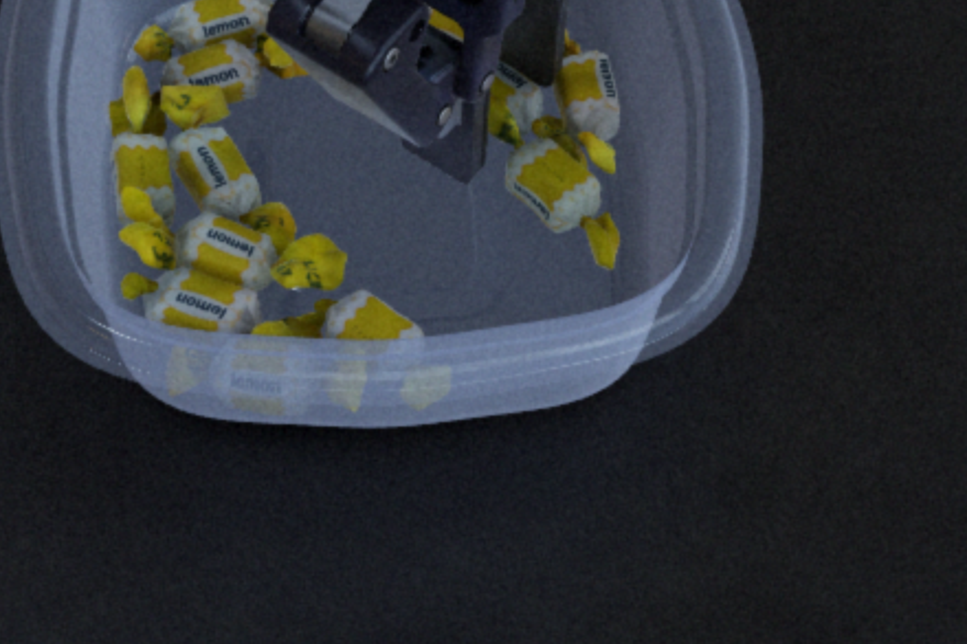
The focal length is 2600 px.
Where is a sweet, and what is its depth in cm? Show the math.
Pixel: (585, 82)
Edge pixels: (558, 110), (617, 94)
Apparent span = sqrt((617 - 558)**2 + (110 - 94)**2) = 61 px
True span ~ 1.5 cm
Distance = focal length * true span / apparent span = 2600 * 1.5 / 61 = 63.9 cm
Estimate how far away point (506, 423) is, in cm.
61.7
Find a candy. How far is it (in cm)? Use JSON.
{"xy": [240, 20], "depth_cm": 66.0}
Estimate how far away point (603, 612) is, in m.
0.591
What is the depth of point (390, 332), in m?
0.611
